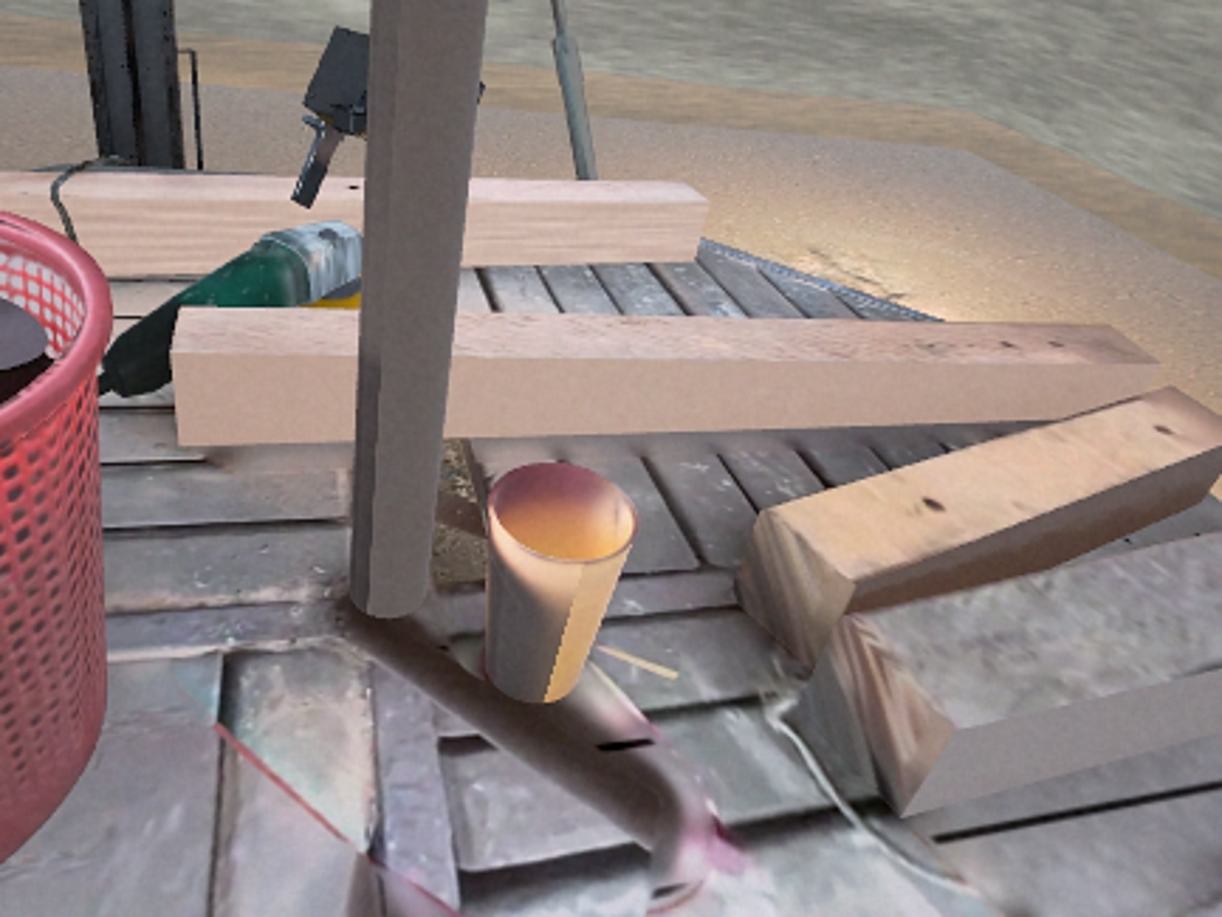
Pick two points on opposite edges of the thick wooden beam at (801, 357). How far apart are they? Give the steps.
Real size ≈ 10.3 cm
Endpoints: (801, 319), (801, 428)
Apparent size = 428 - 319 = 109 px
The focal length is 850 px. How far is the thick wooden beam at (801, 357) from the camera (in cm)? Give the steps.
Distance = focal length · real size / apparent size = 850 · 10.3 / 109 = 80.3 cm
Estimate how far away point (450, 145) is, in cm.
37.2
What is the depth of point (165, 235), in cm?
83.2
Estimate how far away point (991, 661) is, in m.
0.46
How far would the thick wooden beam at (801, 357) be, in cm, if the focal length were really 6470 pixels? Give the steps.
Distance = focal length · real size / apparent size = 6470 · 10.3 / 109 = 611.4 cm
